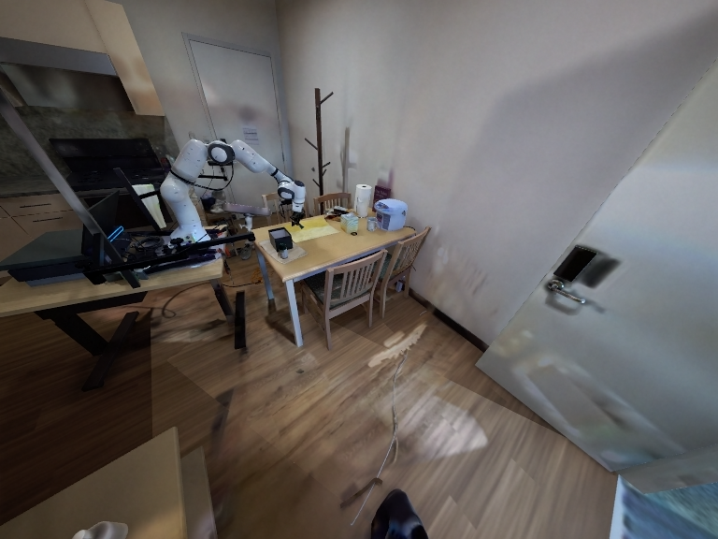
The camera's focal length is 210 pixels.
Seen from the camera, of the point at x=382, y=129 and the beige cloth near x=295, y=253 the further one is the point at x=382, y=129.
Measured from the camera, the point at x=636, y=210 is 86 cm away.
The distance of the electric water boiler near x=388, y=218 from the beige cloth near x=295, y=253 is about 86 cm.
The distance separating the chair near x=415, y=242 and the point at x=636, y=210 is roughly 109 cm.
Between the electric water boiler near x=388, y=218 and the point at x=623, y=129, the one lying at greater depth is the electric water boiler near x=388, y=218.
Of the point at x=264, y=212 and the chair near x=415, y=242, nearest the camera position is the point at x=264, y=212.
